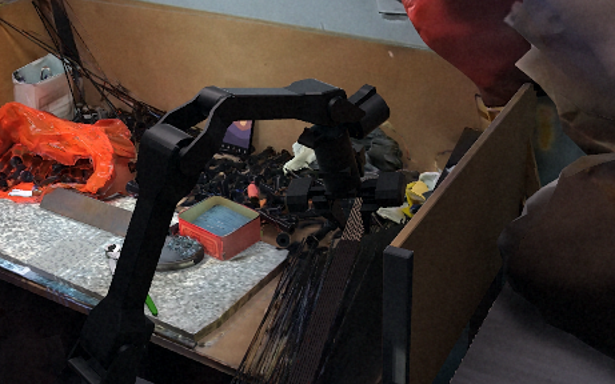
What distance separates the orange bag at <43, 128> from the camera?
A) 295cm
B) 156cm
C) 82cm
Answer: B) 156cm
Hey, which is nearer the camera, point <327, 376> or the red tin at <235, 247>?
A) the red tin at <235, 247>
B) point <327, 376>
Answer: B) point <327, 376>
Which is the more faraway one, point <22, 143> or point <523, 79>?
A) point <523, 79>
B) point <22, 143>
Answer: B) point <22, 143>
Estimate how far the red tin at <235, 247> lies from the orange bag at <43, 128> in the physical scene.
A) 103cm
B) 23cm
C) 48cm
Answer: C) 48cm
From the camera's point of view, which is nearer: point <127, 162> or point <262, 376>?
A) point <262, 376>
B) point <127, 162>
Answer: A) point <262, 376>
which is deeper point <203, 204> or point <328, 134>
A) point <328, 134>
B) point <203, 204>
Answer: B) point <203, 204>
